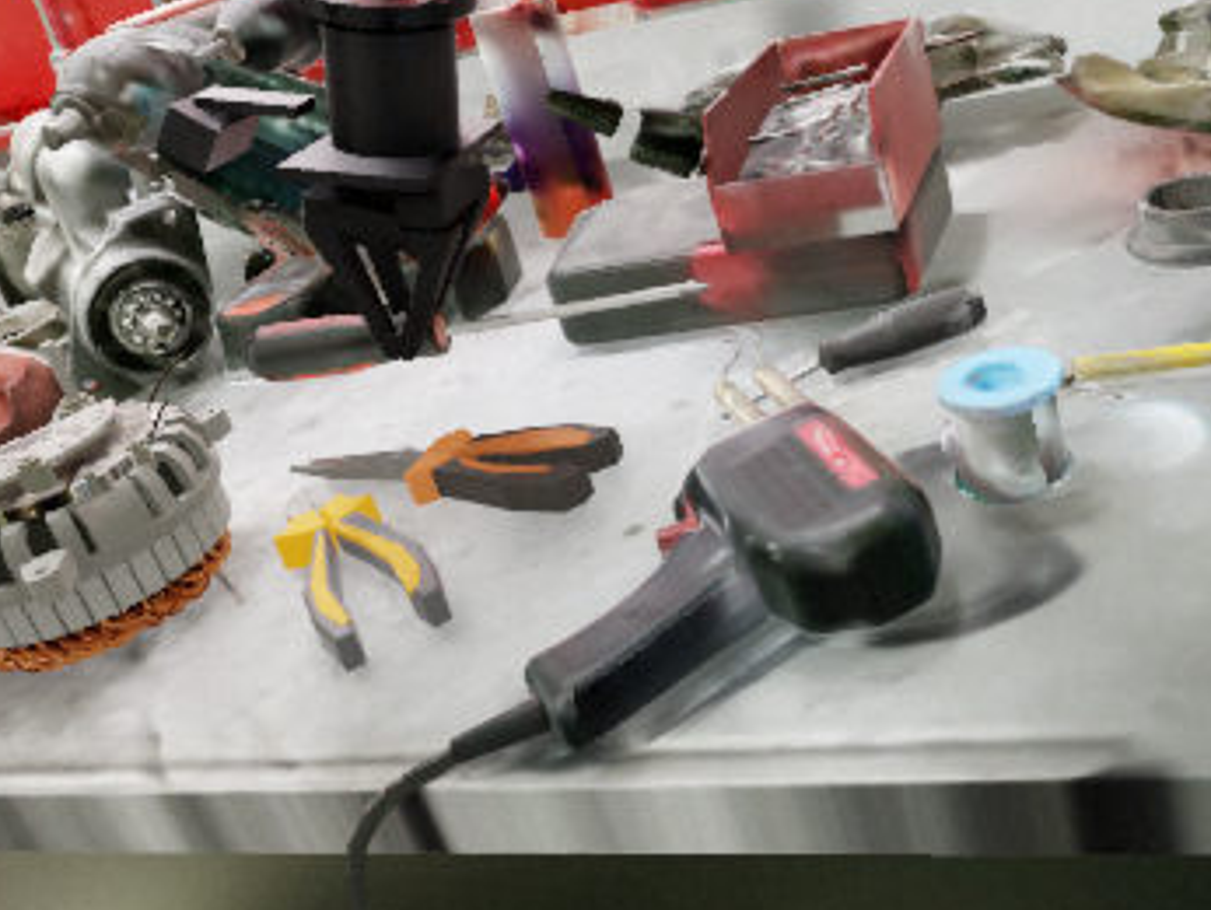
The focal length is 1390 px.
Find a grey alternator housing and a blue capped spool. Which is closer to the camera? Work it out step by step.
Grey alternator housing: pixel (110, 512), depth ≈ 57.2 cm
Blue capped spool: pixel (1016, 446), depth ≈ 51.8 cm
Comparison: 51.8 < 57.2
Answer: blue capped spool
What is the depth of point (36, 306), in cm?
99.3
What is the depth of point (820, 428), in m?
0.528
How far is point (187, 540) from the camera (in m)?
0.605
